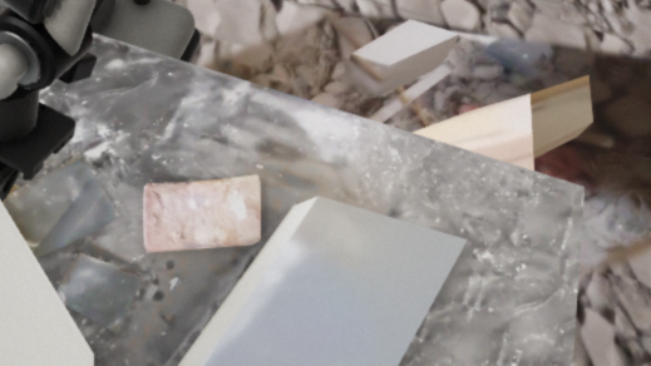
the pink marbled slab located at (237, 204) physical width - 0.066 m.
object length the pink marbled slab located at (237, 204) - 0.109 m.
